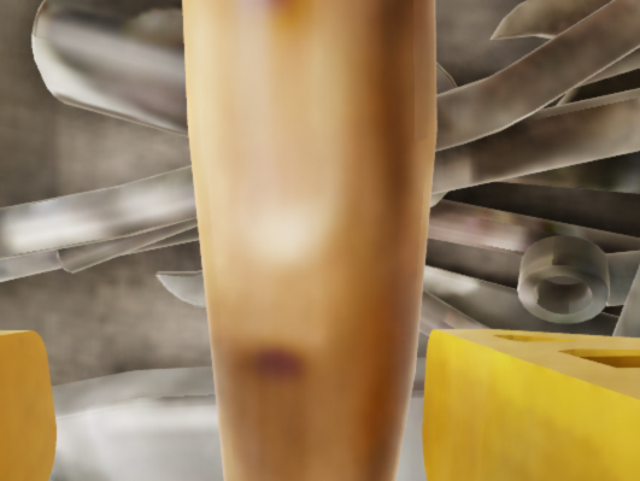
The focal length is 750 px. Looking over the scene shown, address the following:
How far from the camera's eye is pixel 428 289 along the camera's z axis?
0.396 feet

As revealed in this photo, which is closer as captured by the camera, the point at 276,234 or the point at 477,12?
the point at 276,234

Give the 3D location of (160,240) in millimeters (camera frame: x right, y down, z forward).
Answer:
(-22, 0, 101)

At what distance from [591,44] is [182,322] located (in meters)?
0.08

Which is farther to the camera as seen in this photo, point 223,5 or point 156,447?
point 156,447

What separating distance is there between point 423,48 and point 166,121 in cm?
4.1

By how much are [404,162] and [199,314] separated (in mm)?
72

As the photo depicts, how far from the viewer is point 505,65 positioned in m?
0.12

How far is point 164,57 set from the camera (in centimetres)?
9.1

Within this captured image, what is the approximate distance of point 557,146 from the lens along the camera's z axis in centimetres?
9.7

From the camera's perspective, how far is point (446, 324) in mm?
116

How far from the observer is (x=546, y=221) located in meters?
0.12

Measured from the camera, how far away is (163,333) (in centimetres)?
13.0

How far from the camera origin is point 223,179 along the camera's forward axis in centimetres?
6.6

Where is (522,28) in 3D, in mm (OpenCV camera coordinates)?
(27, -28, 102)

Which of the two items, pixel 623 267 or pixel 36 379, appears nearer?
pixel 36 379

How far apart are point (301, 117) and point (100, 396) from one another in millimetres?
68

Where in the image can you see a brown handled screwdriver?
[307, 336]
